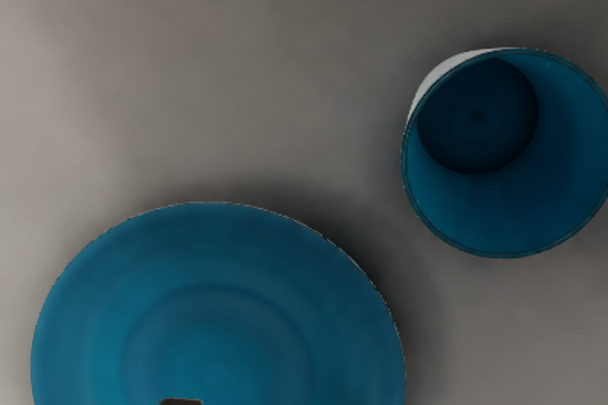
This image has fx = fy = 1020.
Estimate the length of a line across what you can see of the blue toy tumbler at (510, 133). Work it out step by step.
Actual size ≈ 4.1 cm
Edges: (510, 47), (510, 258)
Apparent size = 258 - 47 = 211 px
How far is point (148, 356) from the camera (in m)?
0.274
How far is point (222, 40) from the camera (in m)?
0.249
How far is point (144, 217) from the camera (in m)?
0.255
